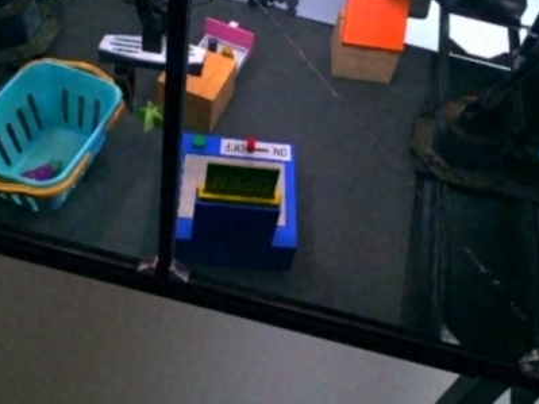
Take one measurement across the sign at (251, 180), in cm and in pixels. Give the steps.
True size ≈ 10.0 cm
Endpoints: (205, 177), (276, 183)
Size in pixels = sqrt((276 - 205)^2 + (183 - 177)^2) = 71 px
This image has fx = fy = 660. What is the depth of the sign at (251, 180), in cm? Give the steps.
Distance = focal length * true size / size in pixels = 660 * 10.0 / 71 = 93.0 cm
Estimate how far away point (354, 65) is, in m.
1.39
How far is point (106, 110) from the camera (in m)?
1.15
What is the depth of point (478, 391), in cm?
109.9
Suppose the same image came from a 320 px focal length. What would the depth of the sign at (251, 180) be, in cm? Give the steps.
Distance = focal length * true size / size in pixels = 320 * 10.0 / 71 = 45.1 cm
